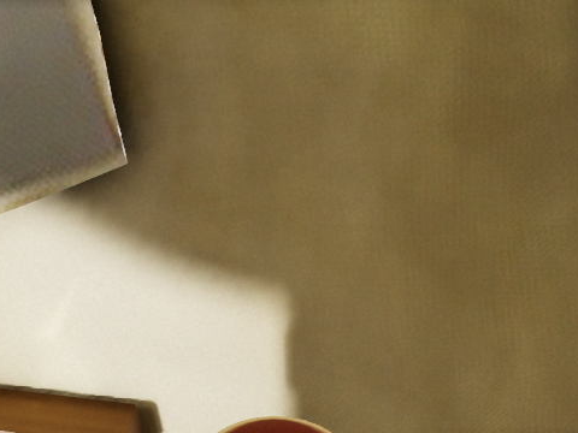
Prompt: please estimate depth for the spot at 444,304
(in inches) Roughly is fine.
Response: 6 inches.

Prompt: Camera distance of the spot at 234,374? (in inches) Roughly is fine.
Response: 6 inches.

Prompt: Work out how far the spot at 444,304 is from the spot at 93,0. (in inches) Roughly is fine.
Response: 4 inches.

Prompt: Give me the range from the camera to the spot at 377,330. (in inches) Roughly is fine.
Response: 6 inches.

Prompt: What's the range from the camera to the spot at 198,348? (in inches) Roughly is fine.
Response: 6 inches.

Prompt: How far into the scene is the spot at 33,34, counting from the camera? (in inches) Roughly is fine.
Response: 4 inches.

